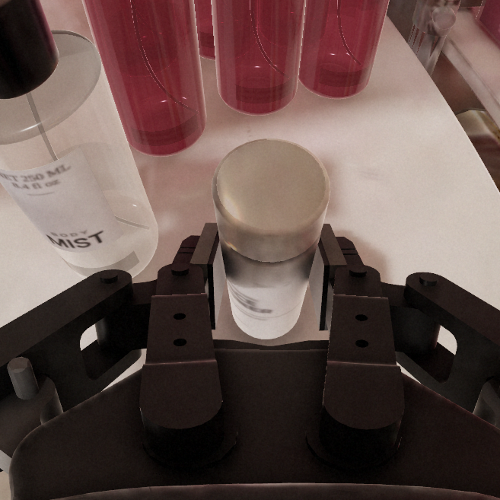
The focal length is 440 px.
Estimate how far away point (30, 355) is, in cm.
7.8
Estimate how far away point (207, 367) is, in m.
0.066
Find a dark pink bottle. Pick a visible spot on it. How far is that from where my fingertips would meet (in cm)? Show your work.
Where the fingertips would meet: pixel (267, 255), depth ≈ 15.4 cm
Dark pink bottle: pixel (263, 40), depth ≈ 23.0 cm
Forward = object depth − fingertip depth = 23.0 − 15.4 = 7.6 cm
Right of the fingertips ≈ 0.1 cm
Down from the fingertips ≈ -10.3 cm
Total distance = √(forward² + right² + down²) = √(7.6² + 0.1² + (-10.3)²) = 12.8 cm
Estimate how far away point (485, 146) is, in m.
0.477
